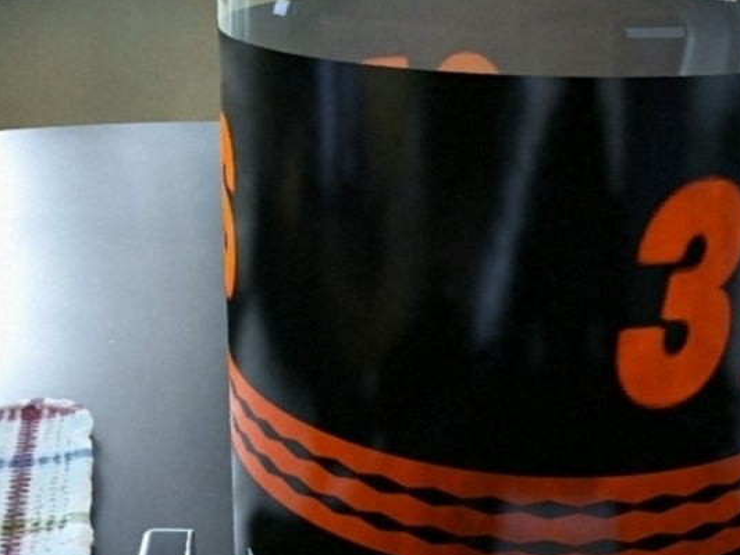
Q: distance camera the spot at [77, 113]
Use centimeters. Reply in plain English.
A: The spot at [77, 113] sits about 133.6cm away.
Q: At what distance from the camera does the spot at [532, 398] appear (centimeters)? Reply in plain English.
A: That's 10.7cm.
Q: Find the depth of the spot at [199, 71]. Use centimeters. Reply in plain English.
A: Close to 144.4cm.
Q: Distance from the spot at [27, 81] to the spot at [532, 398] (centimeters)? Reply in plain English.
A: Approximately 126.6cm.
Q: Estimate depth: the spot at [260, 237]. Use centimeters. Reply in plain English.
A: About 11.8cm from the camera.
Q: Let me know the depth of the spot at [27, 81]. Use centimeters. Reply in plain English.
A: It's roughly 128.0cm from the lens.
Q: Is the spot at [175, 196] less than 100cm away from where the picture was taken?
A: Yep.
